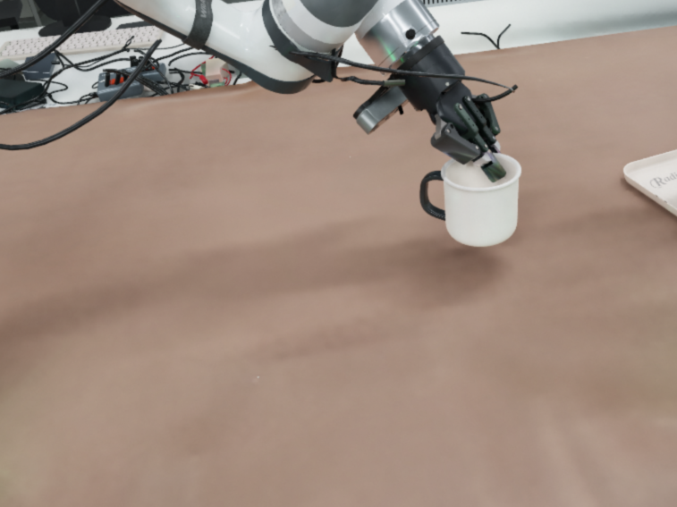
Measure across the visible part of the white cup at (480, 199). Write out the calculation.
Physical span ≈ 12.6 cm
Edge pixels: (420, 199), (517, 199)
Apparent span = 517 - 420 = 97 px
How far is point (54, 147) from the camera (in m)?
1.25
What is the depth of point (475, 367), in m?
0.72
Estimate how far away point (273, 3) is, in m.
0.72
